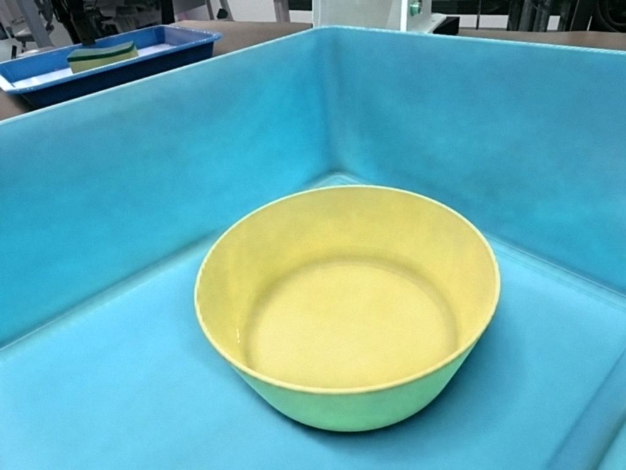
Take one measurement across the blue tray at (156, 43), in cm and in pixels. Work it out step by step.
Actual size ≈ 31.9 cm
Edge pixels: (1, 89), (222, 36)
Size in pixels = √((222 − 1)² + (89 − 36)²) = 227 px
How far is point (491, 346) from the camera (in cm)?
17.9
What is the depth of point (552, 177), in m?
0.198
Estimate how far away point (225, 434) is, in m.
0.161
